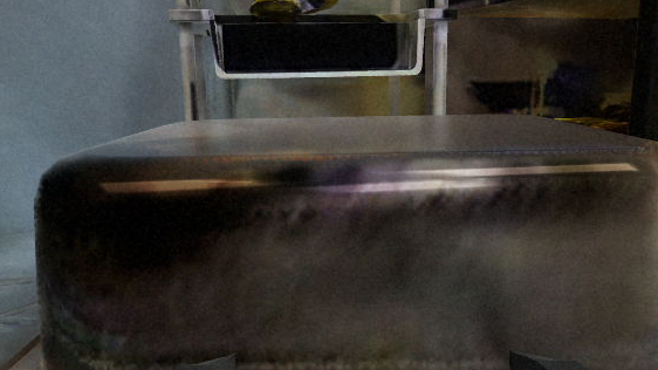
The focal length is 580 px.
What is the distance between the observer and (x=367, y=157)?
22.3 cm

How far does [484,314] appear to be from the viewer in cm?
21.5

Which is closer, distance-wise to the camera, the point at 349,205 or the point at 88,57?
the point at 349,205

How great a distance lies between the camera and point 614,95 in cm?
106.1

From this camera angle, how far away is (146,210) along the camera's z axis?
21.4 centimetres

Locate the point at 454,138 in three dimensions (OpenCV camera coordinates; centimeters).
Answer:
(5.9, -2.2, 27.0)

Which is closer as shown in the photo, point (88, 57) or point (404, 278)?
point (404, 278)

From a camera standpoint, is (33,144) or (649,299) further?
(33,144)

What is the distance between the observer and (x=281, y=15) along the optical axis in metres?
0.658

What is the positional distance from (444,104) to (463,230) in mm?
483

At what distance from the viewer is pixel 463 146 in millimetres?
241

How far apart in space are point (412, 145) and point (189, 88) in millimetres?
429

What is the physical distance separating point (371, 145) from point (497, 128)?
9.8 centimetres

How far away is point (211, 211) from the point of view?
0.213 m

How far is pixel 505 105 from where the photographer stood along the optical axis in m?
0.993

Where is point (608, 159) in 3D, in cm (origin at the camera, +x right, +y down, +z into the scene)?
(10.5, -0.9, 21.6)

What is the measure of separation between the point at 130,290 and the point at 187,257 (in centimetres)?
2.6
